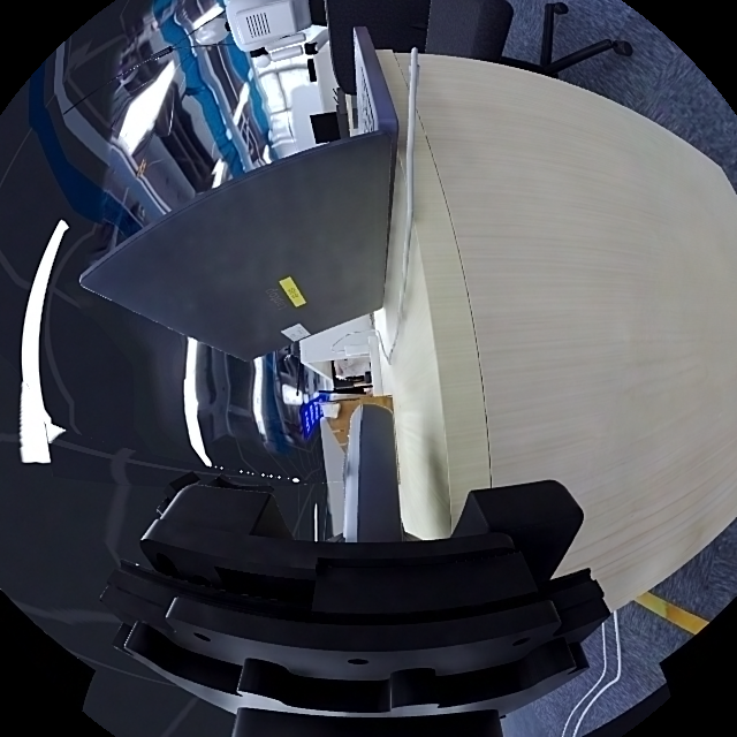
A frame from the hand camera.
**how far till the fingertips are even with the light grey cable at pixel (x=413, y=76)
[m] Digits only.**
0.055

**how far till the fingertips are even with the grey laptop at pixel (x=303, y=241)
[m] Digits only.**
0.157

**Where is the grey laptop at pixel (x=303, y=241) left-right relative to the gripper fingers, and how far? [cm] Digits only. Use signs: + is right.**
-5.9

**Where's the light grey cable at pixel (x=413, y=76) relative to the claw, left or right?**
right

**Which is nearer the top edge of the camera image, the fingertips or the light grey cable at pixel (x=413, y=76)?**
the light grey cable at pixel (x=413, y=76)

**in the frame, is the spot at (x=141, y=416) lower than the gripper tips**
no

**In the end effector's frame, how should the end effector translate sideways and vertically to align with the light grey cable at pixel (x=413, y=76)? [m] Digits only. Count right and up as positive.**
[0.023, 0.248]

